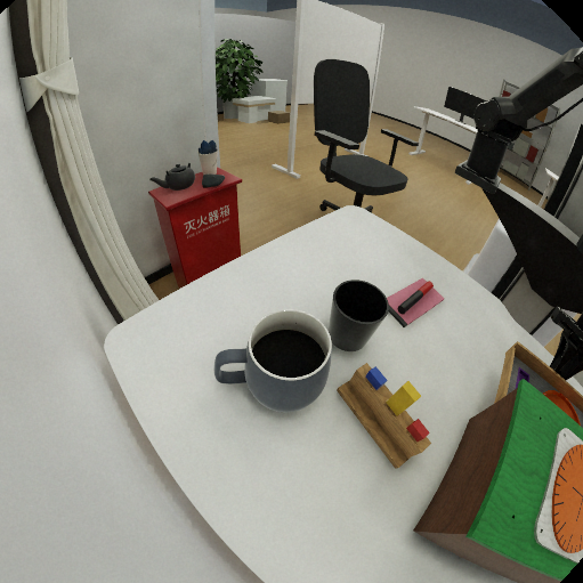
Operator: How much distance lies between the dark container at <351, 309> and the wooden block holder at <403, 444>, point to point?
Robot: 192 millimetres
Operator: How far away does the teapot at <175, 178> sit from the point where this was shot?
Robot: 929 millimetres
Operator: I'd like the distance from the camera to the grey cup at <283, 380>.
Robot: 228 millimetres
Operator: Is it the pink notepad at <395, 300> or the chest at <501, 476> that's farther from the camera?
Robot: The pink notepad
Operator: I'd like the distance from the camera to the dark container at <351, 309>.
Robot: 376 millimetres
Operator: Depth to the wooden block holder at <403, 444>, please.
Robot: 246 millimetres
